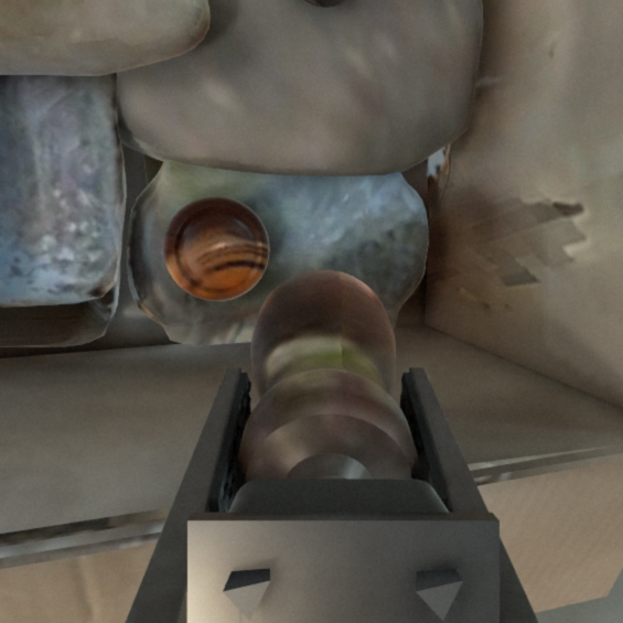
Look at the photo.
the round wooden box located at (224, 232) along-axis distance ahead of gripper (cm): 19.6
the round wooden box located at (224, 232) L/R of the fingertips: left
